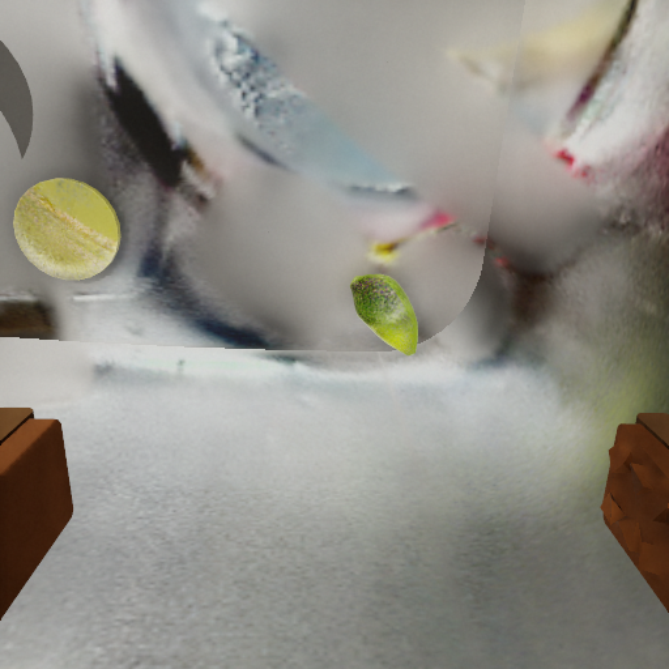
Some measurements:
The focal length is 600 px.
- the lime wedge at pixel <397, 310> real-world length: 1.5 in
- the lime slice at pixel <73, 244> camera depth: 9.9 in
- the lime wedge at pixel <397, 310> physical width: 0.8 in
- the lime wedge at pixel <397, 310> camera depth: 9.9 in
